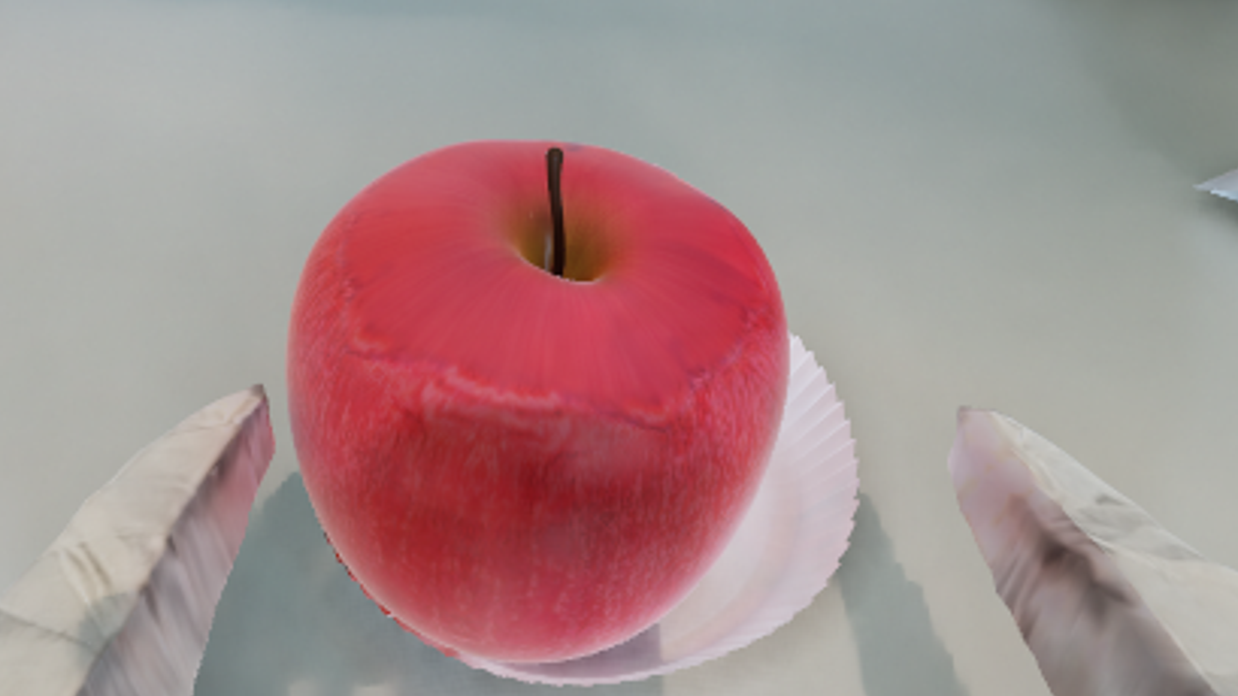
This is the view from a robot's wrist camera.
Operator: Quick check: the red apple @ column 612, row 373 wider than 5 cm? Yes or no?
Robot: yes
